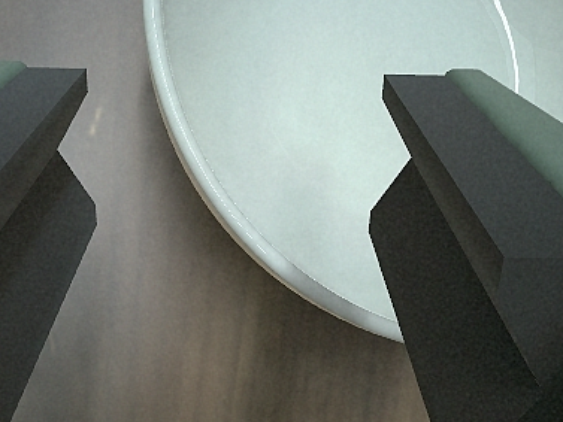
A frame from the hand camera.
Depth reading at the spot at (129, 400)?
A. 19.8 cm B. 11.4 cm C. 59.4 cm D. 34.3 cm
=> A
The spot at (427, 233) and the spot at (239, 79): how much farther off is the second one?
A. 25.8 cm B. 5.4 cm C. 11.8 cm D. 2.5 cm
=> C
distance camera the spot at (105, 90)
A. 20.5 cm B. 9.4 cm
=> A
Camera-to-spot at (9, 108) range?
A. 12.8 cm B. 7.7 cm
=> B
